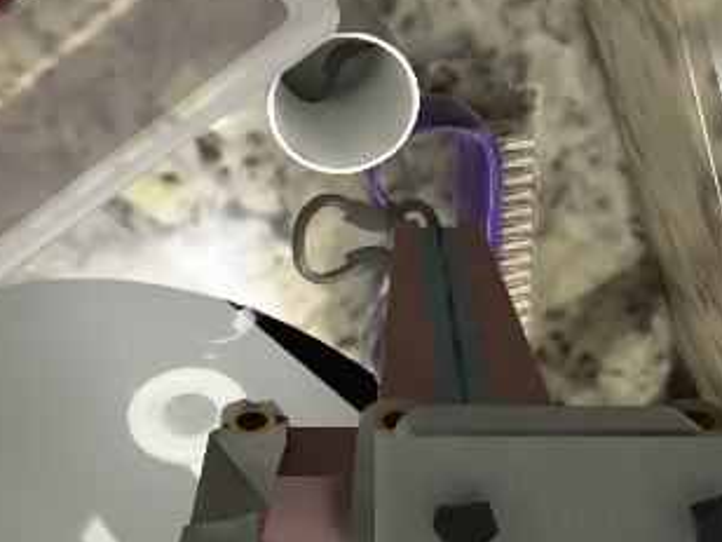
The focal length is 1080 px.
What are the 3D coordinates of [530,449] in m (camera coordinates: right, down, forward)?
(0.011, 0.011, 0.069)

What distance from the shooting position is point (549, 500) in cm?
6.9

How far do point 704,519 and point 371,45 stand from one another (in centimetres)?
23.9

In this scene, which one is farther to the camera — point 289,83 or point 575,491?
point 289,83

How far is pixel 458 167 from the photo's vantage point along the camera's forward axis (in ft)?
1.039

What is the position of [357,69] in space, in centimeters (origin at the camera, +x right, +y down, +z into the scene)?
(-0.1, -5.7, 30.0)

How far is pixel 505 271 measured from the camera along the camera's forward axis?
0.330 meters

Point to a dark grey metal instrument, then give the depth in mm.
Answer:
(376, 254), 210 mm

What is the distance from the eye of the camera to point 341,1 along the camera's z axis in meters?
0.270

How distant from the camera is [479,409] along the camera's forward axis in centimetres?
8.4

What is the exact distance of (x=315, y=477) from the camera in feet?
0.439

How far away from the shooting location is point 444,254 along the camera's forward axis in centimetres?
19.1

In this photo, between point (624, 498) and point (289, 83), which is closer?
point (624, 498)

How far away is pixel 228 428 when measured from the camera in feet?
0.443

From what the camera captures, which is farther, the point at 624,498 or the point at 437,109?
the point at 437,109

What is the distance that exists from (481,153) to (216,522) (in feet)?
0.628

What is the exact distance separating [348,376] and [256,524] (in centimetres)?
37.9
